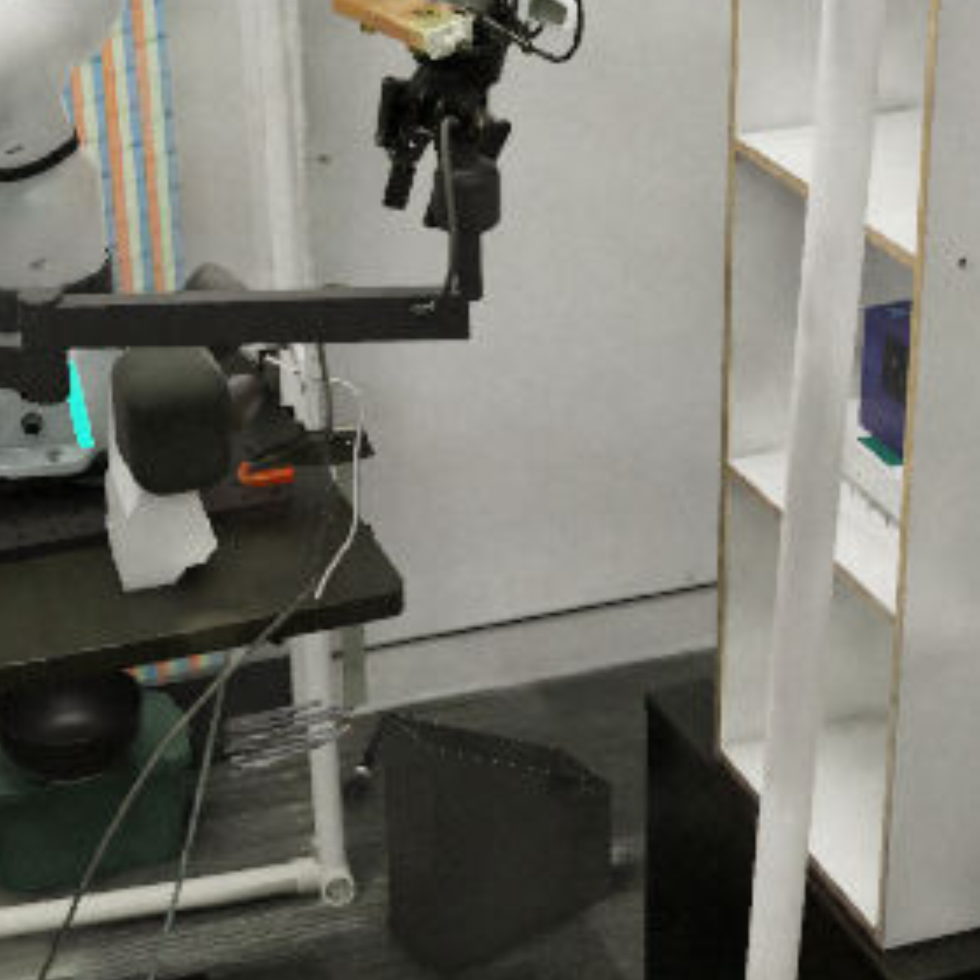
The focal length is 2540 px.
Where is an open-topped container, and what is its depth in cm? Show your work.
Position in the image: (509, 841)
Edge pixels: (497, 735), (497, 952)
Size in the image = 952 - 735 = 217 px
Real size ≈ 24.2 cm
Distance = focal length * real size / size in the image = 2540 * 24.2 / 217 = 283.3 cm
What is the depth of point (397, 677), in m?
3.41
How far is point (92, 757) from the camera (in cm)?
292.3
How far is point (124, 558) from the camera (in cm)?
188.6
